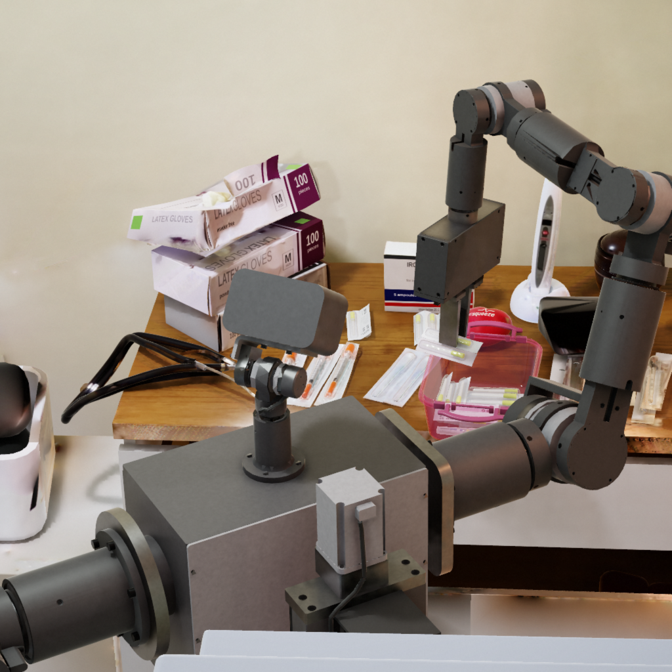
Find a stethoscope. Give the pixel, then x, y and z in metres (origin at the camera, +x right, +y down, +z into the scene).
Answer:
(191, 365), at (-0.194, 0.040, 2.715)

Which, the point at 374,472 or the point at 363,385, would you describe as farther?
the point at 363,385

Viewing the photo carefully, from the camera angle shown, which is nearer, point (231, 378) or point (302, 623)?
point (302, 623)

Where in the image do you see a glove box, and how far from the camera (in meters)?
[227,204], 2.752 meters

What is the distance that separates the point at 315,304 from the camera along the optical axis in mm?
2088

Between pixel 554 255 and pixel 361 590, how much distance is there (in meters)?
0.923

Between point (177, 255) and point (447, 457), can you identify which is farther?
point (177, 255)

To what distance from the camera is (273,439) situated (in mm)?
2151

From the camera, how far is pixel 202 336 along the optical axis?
2.817 meters

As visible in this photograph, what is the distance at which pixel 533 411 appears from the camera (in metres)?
2.395

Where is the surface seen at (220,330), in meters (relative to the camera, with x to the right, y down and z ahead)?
(-0.159, -0.008, 2.786)

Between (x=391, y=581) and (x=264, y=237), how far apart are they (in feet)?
2.880

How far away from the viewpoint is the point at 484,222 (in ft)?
8.334

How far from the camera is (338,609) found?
79.77 inches

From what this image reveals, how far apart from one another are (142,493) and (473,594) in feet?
2.128

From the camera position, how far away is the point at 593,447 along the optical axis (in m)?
2.326

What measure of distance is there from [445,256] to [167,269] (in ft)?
1.619

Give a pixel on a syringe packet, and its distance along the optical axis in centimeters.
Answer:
(336,378), 271.4 centimeters

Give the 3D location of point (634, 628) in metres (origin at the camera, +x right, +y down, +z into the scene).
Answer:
(0.393, 0.385, 2.659)

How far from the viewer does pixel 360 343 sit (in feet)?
9.242
